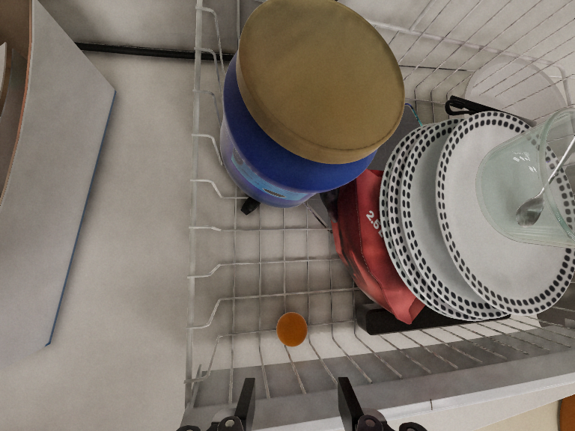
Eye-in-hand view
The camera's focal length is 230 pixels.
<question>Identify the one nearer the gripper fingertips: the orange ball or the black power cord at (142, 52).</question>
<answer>the orange ball</answer>
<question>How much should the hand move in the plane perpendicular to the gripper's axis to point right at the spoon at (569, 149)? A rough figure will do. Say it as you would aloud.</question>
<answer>right by thirty-two centimetres / up by twenty-one centimetres</answer>
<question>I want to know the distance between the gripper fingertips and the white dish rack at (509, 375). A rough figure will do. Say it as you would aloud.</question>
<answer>twenty-four centimetres</answer>
